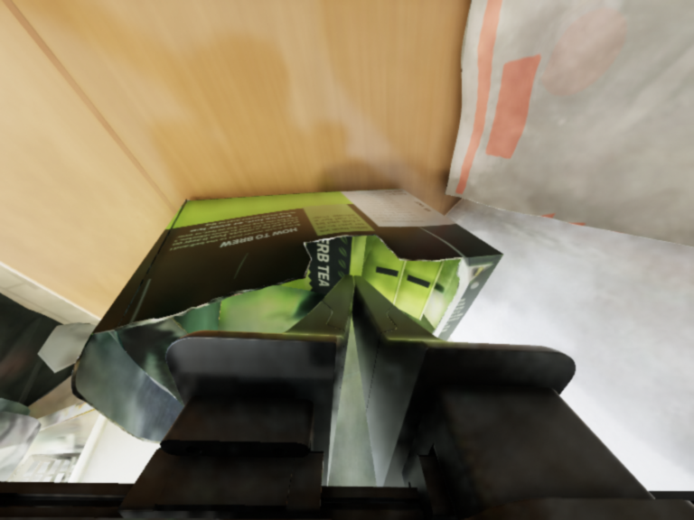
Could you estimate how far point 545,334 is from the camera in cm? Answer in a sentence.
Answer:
The distance between the lens and point 545,334 is 10.4 cm.
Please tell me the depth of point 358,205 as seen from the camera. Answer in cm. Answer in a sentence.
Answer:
Point 358,205 has a depth from the camera of 11.3 cm.
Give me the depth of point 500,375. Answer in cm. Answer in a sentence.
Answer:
Looking through the camera, point 500,375 is about 3.8 cm away.
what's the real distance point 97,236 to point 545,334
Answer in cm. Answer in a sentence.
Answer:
The segment joining point 97,236 and point 545,334 has a length of 23.1 cm.
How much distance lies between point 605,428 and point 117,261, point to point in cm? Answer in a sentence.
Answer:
The vector from point 605,428 to point 117,261 has a length of 24.3 cm.
